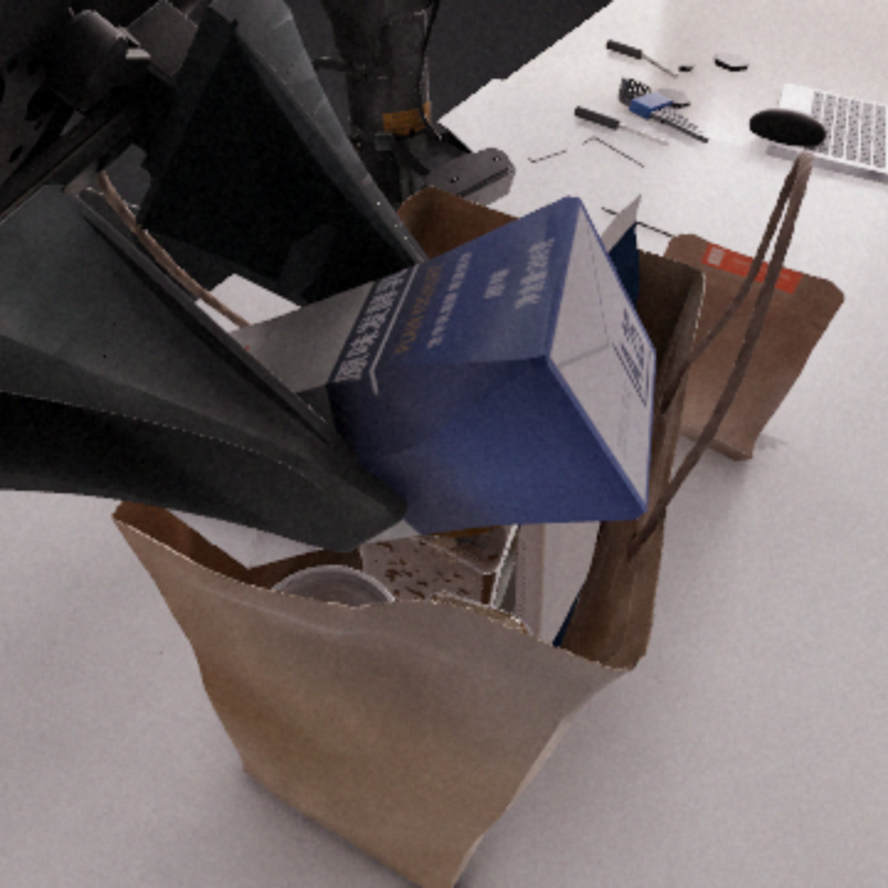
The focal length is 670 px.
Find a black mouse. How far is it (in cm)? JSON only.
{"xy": [797, 134], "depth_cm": 89.7}
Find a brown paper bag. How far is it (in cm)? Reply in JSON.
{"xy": [430, 706], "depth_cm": 21.0}
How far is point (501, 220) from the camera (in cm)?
29.8
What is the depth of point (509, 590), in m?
0.463
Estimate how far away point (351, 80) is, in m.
0.445
